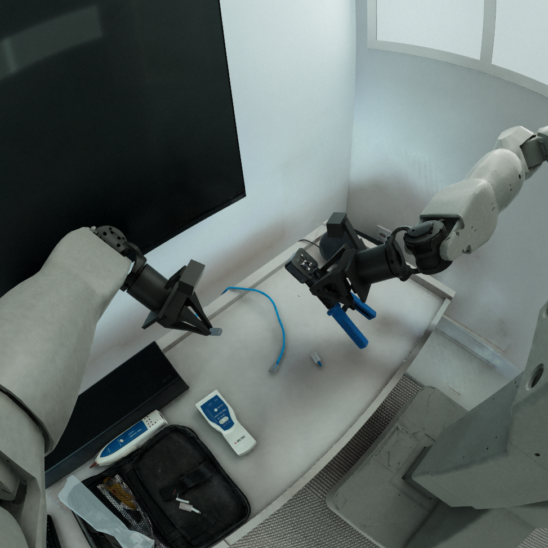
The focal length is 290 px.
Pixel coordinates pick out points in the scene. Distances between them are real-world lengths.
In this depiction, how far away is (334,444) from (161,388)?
336 millimetres

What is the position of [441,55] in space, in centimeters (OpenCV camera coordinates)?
(50.8, -65.3, 58.1)

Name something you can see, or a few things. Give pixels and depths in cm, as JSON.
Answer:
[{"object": "black open tool pouch", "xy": [190, 475], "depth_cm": 39.9}]

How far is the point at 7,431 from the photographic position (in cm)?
9.0

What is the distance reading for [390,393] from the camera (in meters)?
1.04

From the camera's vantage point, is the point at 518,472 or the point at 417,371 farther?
the point at 417,371

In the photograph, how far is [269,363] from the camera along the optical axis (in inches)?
22.68

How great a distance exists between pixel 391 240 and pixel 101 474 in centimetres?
66.5

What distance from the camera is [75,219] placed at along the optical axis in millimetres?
409

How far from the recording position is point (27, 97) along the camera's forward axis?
24.7 cm

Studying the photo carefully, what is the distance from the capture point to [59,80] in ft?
0.88

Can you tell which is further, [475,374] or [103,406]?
[475,374]

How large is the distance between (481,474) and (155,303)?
0.58 m

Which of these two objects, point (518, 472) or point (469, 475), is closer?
point (518, 472)

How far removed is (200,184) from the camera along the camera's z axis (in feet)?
1.86

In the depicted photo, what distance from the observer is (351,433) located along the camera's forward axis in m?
0.45

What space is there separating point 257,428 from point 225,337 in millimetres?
220

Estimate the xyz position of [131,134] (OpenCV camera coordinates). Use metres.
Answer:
(-0.242, -0.237, 0.407)
